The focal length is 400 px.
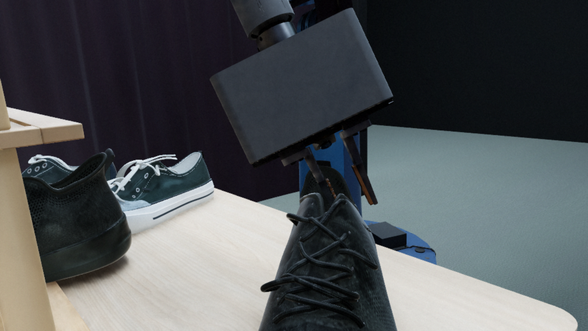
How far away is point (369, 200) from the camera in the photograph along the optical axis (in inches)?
13.97

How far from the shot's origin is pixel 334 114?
33.5cm

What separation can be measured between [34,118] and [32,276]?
0.115m

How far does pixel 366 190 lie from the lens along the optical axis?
35.4 centimetres

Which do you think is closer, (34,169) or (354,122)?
(354,122)

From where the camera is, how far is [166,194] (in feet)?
1.999

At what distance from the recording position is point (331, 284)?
0.796 ft

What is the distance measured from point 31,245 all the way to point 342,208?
0.652 ft

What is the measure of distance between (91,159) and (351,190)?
0.679 metres

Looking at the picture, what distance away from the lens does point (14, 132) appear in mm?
212

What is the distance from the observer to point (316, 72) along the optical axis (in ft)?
1.096

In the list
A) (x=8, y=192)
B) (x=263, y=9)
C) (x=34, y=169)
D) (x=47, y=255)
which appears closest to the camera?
(x=8, y=192)

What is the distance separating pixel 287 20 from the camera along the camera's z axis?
36.8 cm

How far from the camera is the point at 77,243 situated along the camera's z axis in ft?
1.376

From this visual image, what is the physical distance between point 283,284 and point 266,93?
162 millimetres

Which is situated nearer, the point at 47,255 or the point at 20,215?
the point at 20,215

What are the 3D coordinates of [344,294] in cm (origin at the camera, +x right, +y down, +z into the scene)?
(3.1, 7.9, 24.2)

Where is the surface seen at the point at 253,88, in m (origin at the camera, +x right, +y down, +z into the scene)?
(-0.034, -0.066, 0.337)

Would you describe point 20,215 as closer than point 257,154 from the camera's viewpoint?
Yes

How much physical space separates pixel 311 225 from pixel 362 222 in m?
0.052

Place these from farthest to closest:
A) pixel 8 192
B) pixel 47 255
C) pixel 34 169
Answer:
pixel 34 169 > pixel 47 255 > pixel 8 192

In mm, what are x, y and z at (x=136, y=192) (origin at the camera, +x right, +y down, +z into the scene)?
(-232, 40, 585)

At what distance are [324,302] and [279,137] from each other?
0.498 feet
